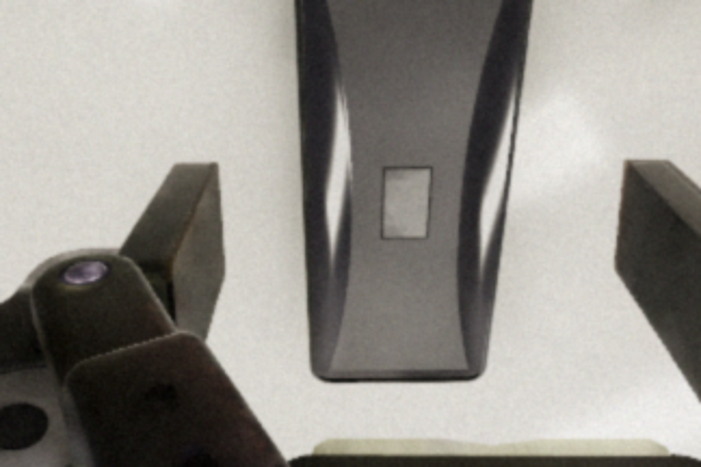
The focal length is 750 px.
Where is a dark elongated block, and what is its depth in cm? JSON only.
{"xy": [409, 284], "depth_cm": 18.6}
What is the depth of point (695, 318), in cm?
10.0
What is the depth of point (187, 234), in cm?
10.1
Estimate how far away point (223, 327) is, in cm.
23.1
